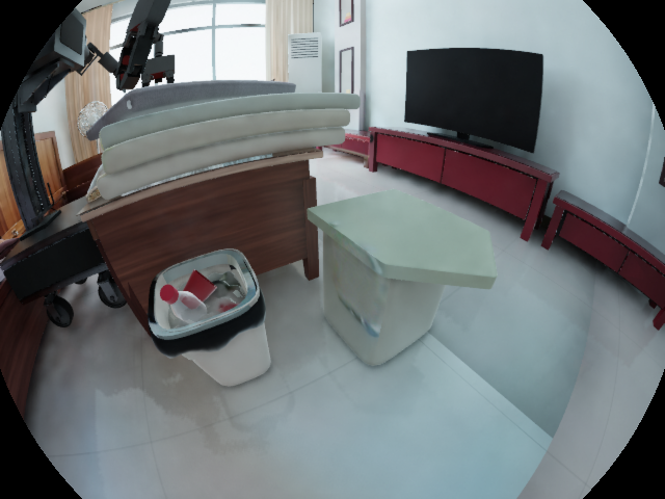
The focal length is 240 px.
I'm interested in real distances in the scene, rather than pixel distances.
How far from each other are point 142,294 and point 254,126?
22.28 inches

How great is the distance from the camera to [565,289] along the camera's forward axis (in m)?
0.777

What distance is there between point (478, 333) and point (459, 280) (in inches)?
17.13

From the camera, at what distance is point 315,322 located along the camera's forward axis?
28.68 inches

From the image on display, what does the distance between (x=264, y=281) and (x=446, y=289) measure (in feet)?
2.265

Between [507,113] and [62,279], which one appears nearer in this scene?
[62,279]

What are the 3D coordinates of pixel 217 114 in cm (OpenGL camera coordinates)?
(-28.2, 33.1, -48.9)

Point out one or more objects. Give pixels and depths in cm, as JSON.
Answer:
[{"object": "green-topped stool", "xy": [380, 247], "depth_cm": 43.8}, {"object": "waste bin", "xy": [217, 322], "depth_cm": 37.2}]

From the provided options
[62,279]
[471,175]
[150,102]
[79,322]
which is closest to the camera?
[150,102]

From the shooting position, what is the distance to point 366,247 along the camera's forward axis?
438 millimetres

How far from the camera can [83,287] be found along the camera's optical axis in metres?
0.778

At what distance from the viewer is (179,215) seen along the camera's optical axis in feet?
1.744

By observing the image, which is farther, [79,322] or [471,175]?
[471,175]

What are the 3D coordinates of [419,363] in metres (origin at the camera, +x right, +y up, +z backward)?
(0.239, -0.314, -0.592)

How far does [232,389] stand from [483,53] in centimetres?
225.0

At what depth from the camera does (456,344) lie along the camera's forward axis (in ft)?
2.075

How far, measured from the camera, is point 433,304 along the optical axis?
59.0cm

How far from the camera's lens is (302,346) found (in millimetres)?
652
